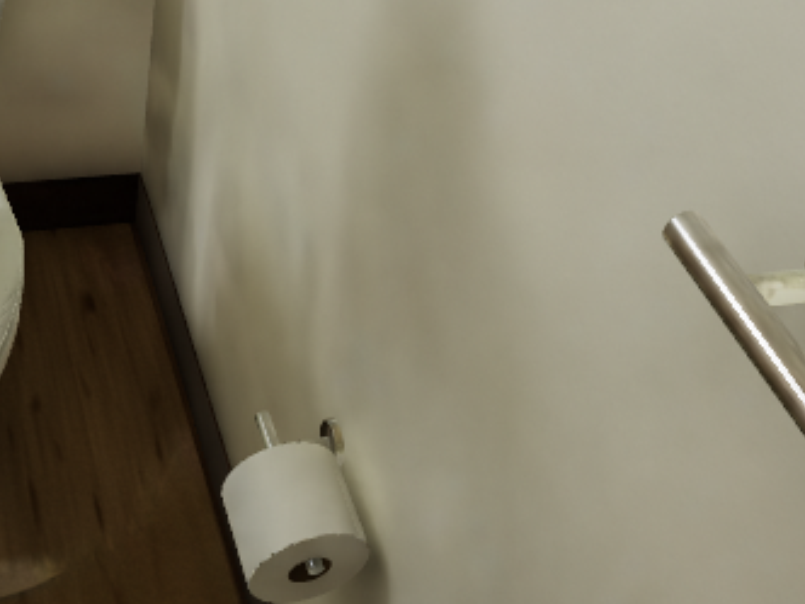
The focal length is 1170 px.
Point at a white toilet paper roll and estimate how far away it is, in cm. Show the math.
Location: (270, 527)
Endpoints: (269, 449), (318, 596)
Span in pixels = √((318 - 269)² + (596 - 449)²) = 155 px
Real span ≈ 15.3 cm
Distance from the camera = focal length × real span / span in pixels = 1170 × 15.3 / 155 = 115.5 cm
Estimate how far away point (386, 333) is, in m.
1.020
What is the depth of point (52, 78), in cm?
183.6
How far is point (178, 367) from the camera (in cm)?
185.9
